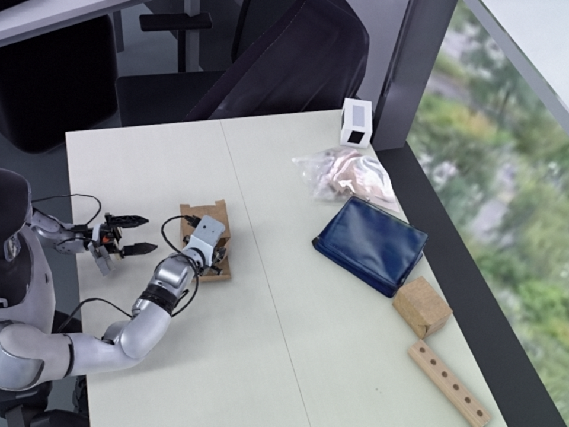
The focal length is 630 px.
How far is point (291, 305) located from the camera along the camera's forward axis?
1353 millimetres

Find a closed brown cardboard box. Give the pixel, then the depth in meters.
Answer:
[422,303], 1.312 meters

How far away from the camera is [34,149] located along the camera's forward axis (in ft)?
8.043

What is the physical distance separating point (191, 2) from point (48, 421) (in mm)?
1565

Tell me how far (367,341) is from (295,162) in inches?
20.61

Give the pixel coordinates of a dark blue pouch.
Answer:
[359, 230]

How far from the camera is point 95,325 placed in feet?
4.165

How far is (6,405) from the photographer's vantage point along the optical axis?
1214 millimetres

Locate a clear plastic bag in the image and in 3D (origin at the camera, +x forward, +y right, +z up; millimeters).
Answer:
(354, 170), at (1551, 172, 106)

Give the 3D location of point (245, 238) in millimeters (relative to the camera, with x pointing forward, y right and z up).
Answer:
(1451, -89, -58)

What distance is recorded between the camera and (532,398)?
5.509 ft

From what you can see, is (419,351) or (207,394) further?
(419,351)

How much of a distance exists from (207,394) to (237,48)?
1.563m

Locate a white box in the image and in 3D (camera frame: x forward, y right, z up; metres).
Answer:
(352,124), at (1.652, 0.179, 0.233)

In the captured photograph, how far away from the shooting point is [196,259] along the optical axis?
1.184 metres

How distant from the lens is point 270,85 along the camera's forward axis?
179.6cm

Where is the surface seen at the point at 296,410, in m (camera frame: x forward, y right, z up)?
(1.208, 0.023, -0.378)

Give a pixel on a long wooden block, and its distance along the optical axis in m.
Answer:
[451,392], 1.238 m

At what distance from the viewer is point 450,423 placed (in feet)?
4.028

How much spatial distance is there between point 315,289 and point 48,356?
0.624 metres

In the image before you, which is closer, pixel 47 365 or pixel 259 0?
pixel 47 365

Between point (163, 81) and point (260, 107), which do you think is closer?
point (260, 107)
